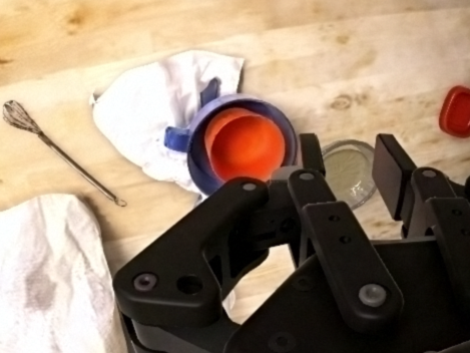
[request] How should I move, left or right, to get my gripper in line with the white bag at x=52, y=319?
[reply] Left.
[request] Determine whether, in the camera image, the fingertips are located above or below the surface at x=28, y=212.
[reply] Above.
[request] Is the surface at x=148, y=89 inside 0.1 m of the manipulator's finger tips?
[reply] No.
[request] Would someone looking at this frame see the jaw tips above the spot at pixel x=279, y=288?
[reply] Yes.
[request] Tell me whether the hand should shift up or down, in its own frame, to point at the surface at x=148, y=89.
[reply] Down.
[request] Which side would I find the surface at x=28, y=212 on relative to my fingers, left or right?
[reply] Left.
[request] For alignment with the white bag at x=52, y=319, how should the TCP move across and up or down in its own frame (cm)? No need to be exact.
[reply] Left: 26 cm; down: 23 cm.
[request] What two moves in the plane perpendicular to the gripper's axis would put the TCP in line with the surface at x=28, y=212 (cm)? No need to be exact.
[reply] Left: 28 cm; down: 13 cm.
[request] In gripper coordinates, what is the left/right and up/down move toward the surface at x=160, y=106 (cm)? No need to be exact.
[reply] Left: 14 cm; down: 4 cm.
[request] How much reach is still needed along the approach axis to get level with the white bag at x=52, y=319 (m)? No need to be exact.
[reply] About 0.08 m.
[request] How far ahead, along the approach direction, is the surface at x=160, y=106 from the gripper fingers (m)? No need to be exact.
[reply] About 0.20 m.
